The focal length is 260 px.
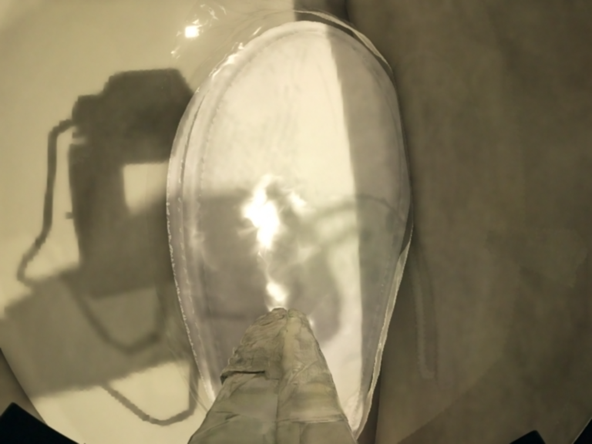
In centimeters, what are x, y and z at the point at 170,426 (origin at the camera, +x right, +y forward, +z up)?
(-8.1, 12.0, -13.3)

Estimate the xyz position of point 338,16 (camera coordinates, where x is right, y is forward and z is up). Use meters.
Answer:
(0.028, 0.132, 0.133)

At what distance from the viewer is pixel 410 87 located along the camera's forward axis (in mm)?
110

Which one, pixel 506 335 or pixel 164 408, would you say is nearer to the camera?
pixel 506 335

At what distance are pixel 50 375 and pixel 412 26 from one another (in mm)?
281

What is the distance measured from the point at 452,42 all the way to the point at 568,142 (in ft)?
0.208

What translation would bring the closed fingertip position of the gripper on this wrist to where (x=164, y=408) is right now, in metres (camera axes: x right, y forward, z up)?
(-0.077, 0.016, -0.076)

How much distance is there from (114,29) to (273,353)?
16.8cm

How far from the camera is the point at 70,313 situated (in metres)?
0.096

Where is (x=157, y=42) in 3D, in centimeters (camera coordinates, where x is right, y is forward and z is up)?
(-7.1, 9.9, 9.2)

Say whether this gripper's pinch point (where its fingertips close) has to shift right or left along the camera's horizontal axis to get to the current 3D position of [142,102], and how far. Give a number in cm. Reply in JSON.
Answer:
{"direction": "left", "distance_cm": 7.0}

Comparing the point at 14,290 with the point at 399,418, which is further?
the point at 399,418

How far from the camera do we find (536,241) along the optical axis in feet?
0.218

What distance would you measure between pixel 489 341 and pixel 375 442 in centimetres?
19.9

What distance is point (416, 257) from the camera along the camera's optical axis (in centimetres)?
13.1

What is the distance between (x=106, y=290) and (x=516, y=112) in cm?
19.2

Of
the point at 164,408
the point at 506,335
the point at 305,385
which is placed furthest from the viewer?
the point at 164,408

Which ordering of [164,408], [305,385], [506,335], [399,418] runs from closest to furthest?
[305,385], [506,335], [164,408], [399,418]

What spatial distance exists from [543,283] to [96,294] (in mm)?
195

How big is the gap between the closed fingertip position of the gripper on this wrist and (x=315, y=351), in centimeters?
3.3

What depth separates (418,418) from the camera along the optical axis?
0.439 ft

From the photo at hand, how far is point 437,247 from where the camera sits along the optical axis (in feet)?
0.381

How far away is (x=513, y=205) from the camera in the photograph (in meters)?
0.075

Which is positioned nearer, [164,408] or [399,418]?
[164,408]

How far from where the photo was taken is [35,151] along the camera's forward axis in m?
0.082

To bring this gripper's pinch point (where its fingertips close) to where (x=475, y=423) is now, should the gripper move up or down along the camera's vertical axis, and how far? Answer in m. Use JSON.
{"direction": "down", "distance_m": 0.071}

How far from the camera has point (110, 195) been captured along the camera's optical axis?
4.01 inches
